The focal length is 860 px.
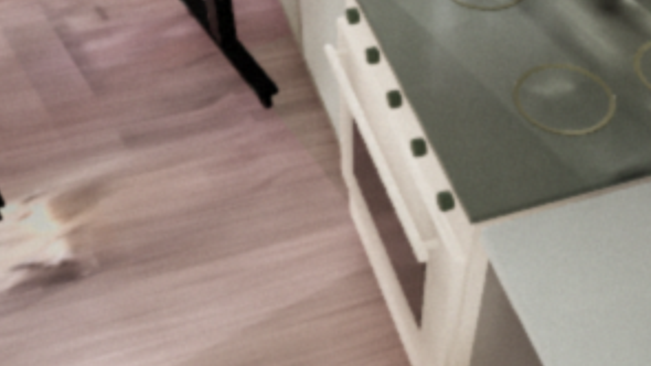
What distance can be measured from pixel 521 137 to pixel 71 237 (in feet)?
5.061

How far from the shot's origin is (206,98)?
2.973m

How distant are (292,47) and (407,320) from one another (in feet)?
4.558

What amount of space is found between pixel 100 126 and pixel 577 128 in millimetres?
1800

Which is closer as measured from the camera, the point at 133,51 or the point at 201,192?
the point at 201,192

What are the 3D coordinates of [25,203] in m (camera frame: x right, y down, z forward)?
(-0.901, 0.061, 2.696)

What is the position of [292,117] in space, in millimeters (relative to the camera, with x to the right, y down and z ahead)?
(-109, -219, 2898)

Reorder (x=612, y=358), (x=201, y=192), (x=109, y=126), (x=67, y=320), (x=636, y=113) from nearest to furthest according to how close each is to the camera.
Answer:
(x=612, y=358), (x=636, y=113), (x=67, y=320), (x=201, y=192), (x=109, y=126)

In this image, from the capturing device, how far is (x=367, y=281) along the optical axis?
96.93 inches

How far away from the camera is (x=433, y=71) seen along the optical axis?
1.679m

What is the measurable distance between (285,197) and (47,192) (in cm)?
72.6

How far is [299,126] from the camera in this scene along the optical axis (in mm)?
2870

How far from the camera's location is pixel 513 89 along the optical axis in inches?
64.49

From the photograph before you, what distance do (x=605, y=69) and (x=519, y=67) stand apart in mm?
174

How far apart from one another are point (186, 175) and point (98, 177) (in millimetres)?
270

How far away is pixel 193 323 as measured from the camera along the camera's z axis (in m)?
2.399

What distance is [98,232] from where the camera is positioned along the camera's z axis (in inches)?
102.92

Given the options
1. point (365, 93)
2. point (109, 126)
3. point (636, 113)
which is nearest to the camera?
point (636, 113)

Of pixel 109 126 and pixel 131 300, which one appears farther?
pixel 109 126

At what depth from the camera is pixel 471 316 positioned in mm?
1695

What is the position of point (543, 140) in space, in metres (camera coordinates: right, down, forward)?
(0.403, -0.079, 1.549)

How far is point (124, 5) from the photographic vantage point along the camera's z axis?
3.315 m

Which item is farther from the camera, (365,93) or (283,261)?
(283,261)
